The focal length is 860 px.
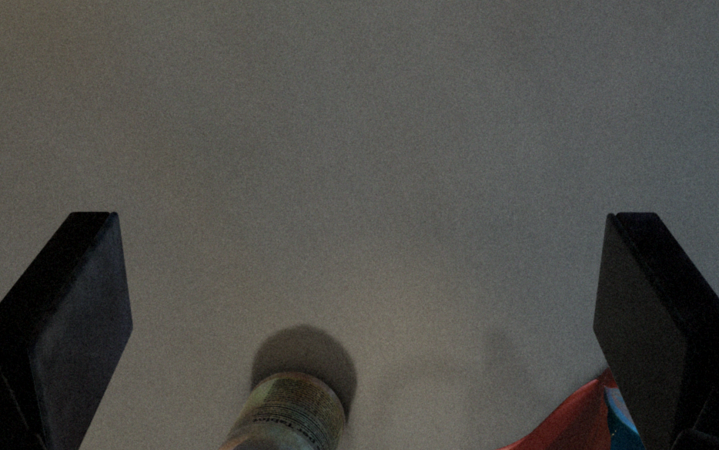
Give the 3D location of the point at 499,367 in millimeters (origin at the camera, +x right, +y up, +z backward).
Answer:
(73, -74, -447)

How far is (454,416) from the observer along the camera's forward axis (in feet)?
1.506

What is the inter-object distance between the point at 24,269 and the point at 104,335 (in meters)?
0.384

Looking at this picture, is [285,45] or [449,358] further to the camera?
[449,358]

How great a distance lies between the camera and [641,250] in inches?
4.57

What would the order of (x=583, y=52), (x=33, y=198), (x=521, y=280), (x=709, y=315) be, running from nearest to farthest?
(x=709, y=315) < (x=583, y=52) < (x=521, y=280) < (x=33, y=198)

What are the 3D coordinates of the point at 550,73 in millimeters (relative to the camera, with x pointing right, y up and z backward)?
(89, 71, -402)

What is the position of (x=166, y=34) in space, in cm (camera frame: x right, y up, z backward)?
(-9.6, 9.4, -42.6)

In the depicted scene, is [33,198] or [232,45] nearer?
[232,45]

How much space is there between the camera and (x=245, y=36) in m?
0.420

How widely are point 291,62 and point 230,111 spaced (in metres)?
0.041

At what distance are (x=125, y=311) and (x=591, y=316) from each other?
33.7 centimetres

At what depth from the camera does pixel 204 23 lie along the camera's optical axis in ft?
1.382

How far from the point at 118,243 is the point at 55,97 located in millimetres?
345

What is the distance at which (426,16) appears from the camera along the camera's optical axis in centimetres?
40.3

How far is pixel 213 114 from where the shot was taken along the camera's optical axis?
433 mm

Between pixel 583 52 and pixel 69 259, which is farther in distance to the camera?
pixel 583 52

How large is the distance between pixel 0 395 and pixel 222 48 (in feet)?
1.172

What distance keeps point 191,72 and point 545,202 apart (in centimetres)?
18.7

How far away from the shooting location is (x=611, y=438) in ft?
1.319

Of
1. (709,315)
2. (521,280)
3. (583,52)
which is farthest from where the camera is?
(521,280)

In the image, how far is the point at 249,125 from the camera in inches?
17.01

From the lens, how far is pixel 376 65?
414 mm
